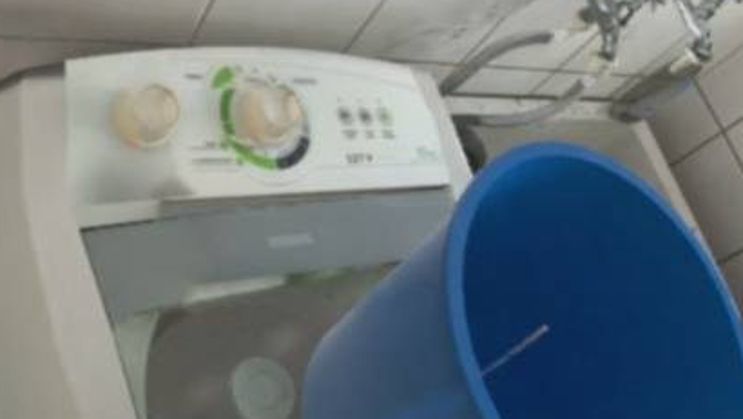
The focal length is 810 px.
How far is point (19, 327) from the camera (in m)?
0.634
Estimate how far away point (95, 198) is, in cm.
69.1
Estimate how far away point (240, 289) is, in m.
0.732
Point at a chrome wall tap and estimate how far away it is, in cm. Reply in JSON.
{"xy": [709, 8], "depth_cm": 108.3}
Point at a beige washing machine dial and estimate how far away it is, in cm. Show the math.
Pixel: (269, 113)
Endpoints: (243, 126), (300, 105)
Size in pixels = √((300 - 243)² + (126 - 105)²) = 61 px
Actual size ≈ 5.9 cm
Distance from the camera = focal length × actual size / size in pixels = 810 × 5.9 / 61 = 78.3 cm
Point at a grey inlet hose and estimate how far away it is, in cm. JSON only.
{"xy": [546, 111], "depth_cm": 103.5}
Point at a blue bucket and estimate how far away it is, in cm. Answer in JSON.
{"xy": [595, 378], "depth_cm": 72.5}
